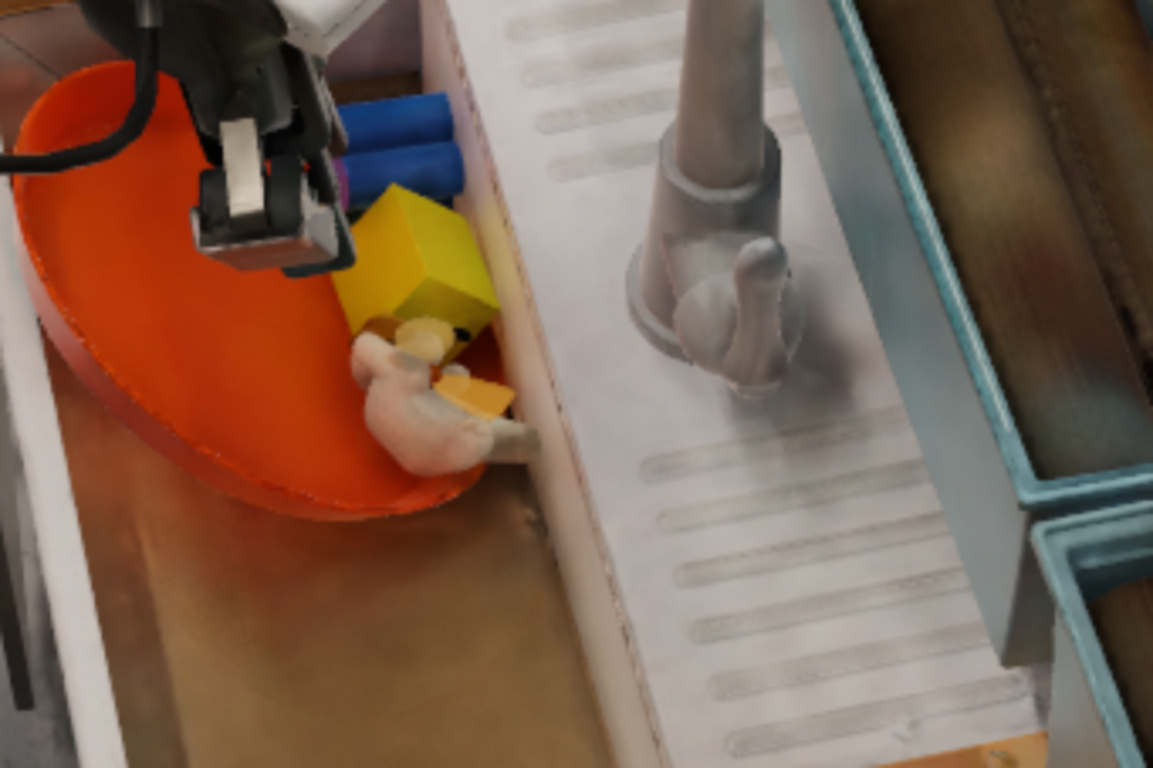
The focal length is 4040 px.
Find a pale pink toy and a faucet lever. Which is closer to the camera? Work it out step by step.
Pale pink toy: pixel (397, 407), depth ≈ 127.5 cm
Faucet lever: pixel (762, 279), depth ≈ 110.9 cm
Depths: 110.9 < 127.5
Answer: faucet lever
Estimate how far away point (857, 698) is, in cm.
114.2
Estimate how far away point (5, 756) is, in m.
1.79
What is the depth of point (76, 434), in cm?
131.6
